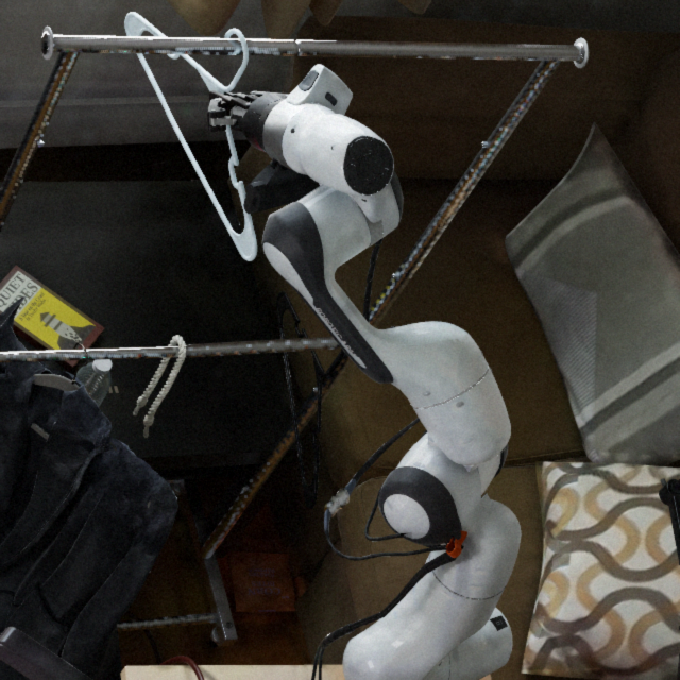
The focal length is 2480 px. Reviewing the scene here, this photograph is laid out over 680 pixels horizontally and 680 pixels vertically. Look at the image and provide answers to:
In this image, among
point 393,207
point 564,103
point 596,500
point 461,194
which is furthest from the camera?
point 564,103

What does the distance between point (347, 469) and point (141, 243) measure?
547 millimetres

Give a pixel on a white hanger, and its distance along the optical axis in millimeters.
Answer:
(244,241), 3274 millimeters

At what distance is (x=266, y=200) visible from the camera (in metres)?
3.12

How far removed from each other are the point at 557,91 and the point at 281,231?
1779 mm

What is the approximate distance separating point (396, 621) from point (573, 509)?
1.09 meters

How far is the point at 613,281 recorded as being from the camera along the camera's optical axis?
463.7 centimetres

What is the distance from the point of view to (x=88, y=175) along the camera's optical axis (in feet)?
16.61

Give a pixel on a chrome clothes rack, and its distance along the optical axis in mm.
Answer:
(430,50), 3291 mm

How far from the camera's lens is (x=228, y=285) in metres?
4.48

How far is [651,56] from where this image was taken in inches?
189.49

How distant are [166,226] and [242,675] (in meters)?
1.04

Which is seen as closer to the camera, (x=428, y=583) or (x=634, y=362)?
(x=428, y=583)

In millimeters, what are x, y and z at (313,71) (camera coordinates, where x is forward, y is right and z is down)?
(3091, -32, -334)

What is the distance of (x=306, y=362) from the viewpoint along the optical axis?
4523 mm

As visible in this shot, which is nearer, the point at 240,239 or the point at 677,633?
the point at 240,239

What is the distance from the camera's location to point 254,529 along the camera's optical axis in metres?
4.78

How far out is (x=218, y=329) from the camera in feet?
14.51

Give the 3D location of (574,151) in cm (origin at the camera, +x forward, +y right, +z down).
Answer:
(484.1, 45.7, -36.8)
